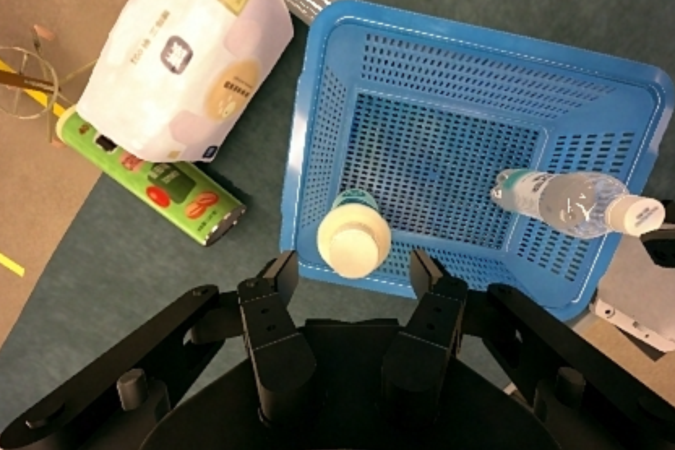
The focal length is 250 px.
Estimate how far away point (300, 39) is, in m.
0.307
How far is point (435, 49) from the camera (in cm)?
23.0
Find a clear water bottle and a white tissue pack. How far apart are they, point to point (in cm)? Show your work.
Clear water bottle: pixel (591, 195), depth: about 20.5 cm
White tissue pack: pixel (176, 111), depth: about 22.7 cm
Gap across the image: about 37.1 cm
Depth gap = 22.7 - 20.5 = 2.2 cm
Total distance = sqrt(gap across the image^2 + depth gap^2) = sqrt(37.1^2 + 2.2^2) = 37.2 cm
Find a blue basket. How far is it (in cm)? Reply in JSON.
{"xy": [328, 44], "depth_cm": 22.3}
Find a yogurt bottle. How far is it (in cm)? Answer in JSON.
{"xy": [367, 208], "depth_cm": 20.5}
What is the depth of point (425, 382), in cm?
4.9
